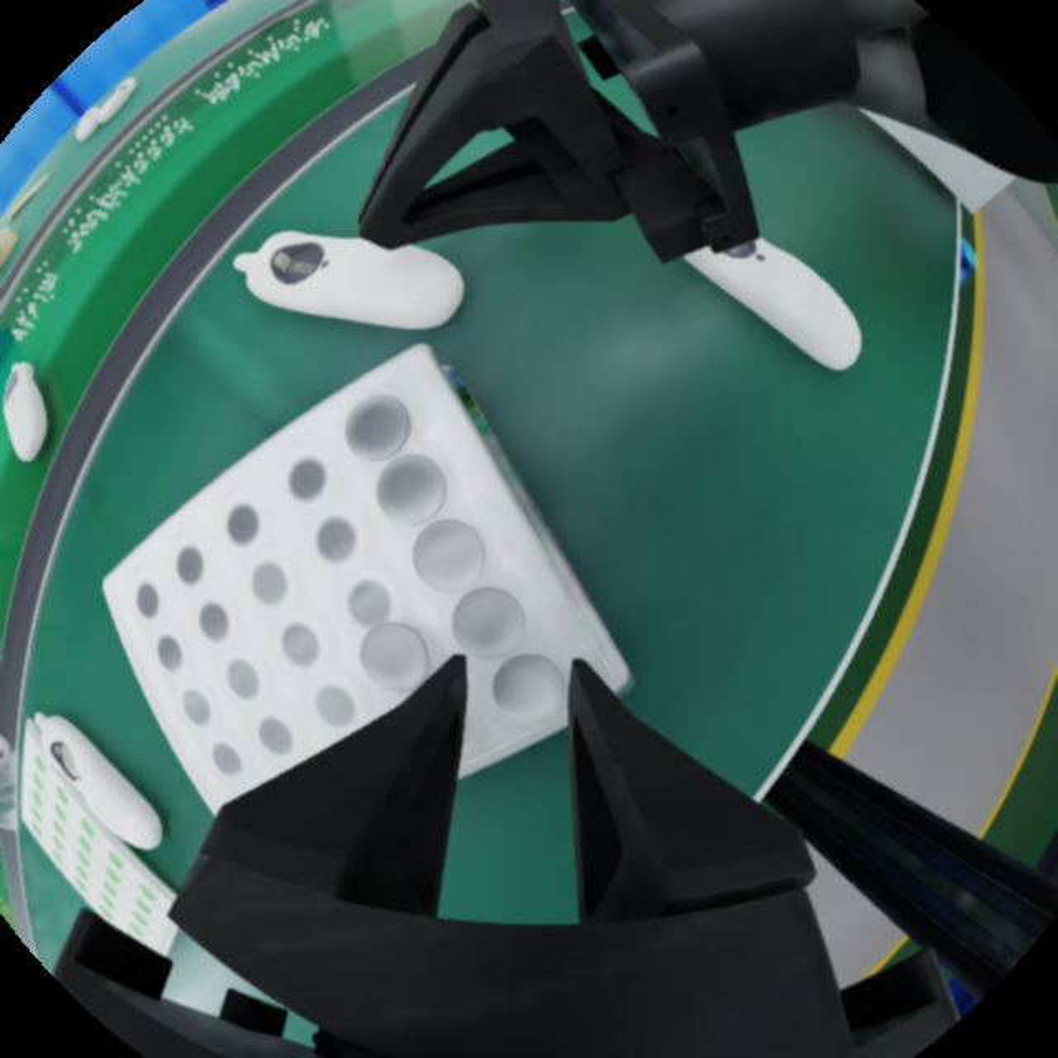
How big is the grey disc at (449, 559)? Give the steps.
Actual size ≈ 2.0 cm
Opposite edges: (449, 519), (449, 593)
Apparent size = 593 - 519 = 74 px
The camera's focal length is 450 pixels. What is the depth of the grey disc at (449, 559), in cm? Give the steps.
Depth = focal length × actual size / apparent size = 450 × 2.0 / 74 = 12.2 cm
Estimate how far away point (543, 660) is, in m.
0.118
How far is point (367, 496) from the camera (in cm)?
12.3
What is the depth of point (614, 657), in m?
0.133
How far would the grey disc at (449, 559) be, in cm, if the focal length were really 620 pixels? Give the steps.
Depth = focal length × actual size / apparent size = 620 × 2.0 / 74 = 16.8 cm
